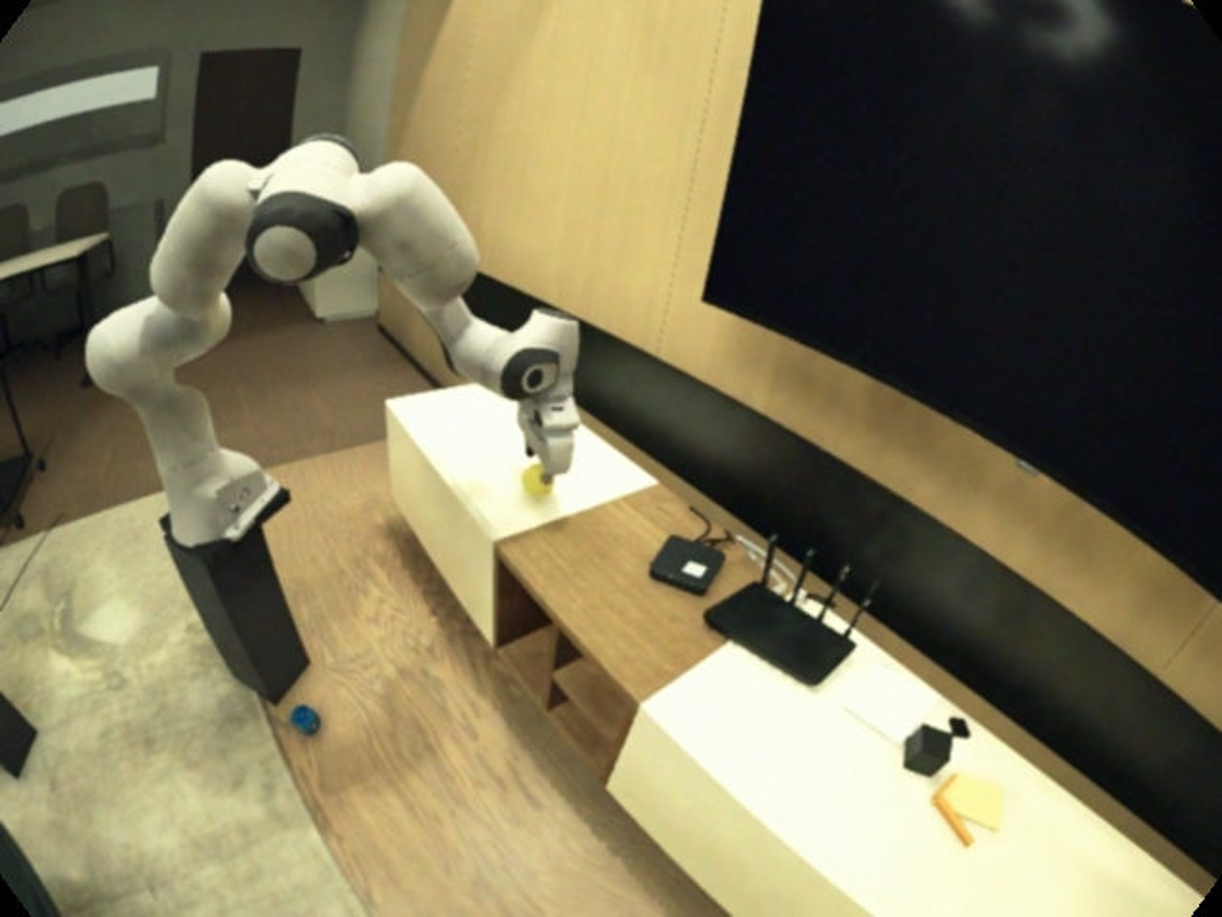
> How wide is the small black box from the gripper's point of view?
0.105 m
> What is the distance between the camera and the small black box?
0.835 m
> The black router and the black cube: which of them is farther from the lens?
the black router
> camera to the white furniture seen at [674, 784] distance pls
0.591 m
